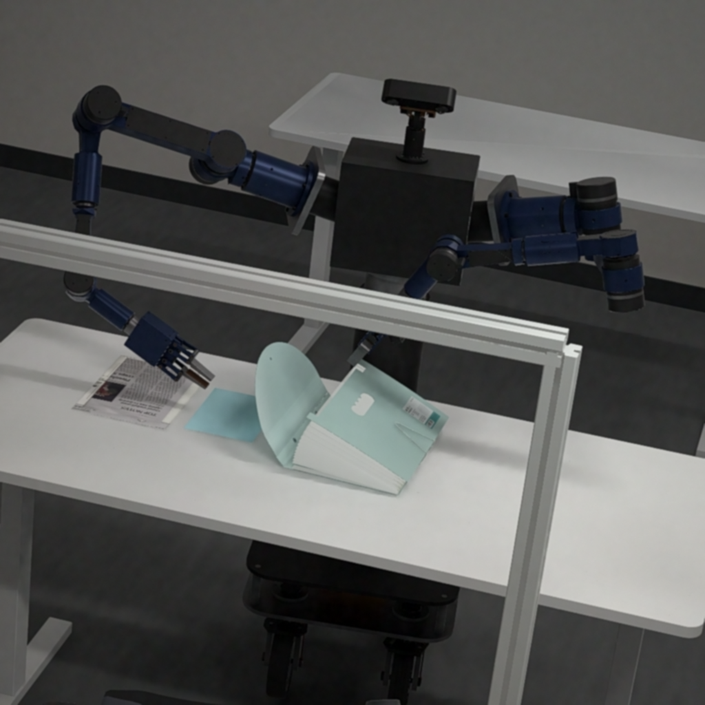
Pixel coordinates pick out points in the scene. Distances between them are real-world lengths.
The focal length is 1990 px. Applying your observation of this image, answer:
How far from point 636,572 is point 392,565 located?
0.470 meters

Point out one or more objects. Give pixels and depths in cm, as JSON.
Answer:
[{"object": "light teal accordion folder", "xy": [341, 434], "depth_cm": 397.7}, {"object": "light blue paper sheet", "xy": [212, 417], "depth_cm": 419.7}]

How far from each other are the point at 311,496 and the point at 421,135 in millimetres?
857

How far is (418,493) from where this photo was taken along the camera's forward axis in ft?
13.098

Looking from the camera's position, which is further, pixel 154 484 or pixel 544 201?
pixel 544 201

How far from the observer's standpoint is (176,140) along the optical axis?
417.5 centimetres

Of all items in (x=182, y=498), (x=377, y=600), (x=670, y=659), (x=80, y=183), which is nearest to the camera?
(x=182, y=498)

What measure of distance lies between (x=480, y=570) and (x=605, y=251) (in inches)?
27.40

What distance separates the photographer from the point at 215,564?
518.3 centimetres

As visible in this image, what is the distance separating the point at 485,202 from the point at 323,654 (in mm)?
1242

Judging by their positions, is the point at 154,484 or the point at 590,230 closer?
the point at 154,484

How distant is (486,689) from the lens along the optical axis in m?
4.794

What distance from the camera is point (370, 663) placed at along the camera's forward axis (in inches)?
190.64

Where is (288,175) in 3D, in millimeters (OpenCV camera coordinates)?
(-138, -383, 4298)

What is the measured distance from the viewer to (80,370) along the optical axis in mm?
4340

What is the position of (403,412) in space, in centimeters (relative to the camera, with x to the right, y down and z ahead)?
(10.6, 12.6, 416.7)

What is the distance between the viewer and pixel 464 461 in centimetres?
414.4

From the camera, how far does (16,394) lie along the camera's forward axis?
4.200 meters
